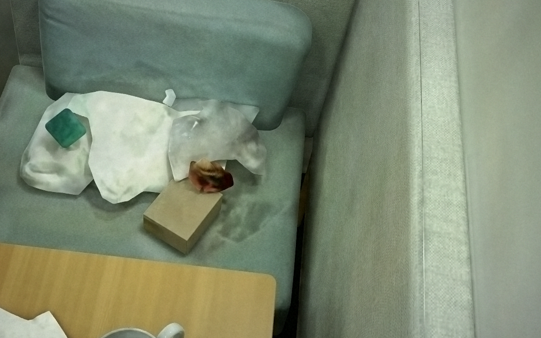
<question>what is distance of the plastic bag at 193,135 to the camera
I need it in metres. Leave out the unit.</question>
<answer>1.49</answer>
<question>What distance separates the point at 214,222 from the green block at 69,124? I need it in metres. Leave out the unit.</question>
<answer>0.32</answer>
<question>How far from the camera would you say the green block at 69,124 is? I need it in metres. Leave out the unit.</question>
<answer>1.48</answer>
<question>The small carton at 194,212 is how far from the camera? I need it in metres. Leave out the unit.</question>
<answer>1.47</answer>
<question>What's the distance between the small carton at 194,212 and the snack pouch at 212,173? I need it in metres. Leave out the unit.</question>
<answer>0.08</answer>
